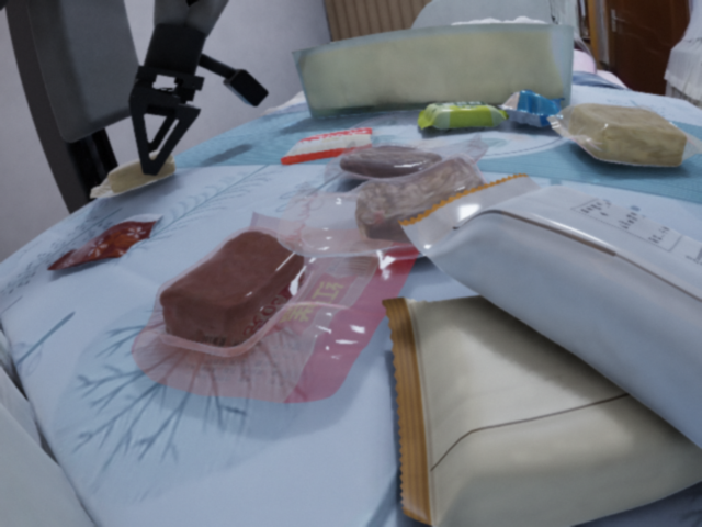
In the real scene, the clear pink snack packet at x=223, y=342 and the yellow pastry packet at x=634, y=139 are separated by 23.2 centimeters, point to point.
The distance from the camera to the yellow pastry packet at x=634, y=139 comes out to 16.0 centimeters.
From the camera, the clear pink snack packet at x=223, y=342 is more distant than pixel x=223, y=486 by 2.8 centimeters.
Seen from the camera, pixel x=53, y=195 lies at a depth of 144.7 centimeters.
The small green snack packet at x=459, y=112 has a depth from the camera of 26.5 centimeters.
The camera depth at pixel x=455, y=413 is 6.3 centimeters.
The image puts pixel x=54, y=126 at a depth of 47.6 centimeters.
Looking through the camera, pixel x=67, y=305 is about 15.5 centimeters away.
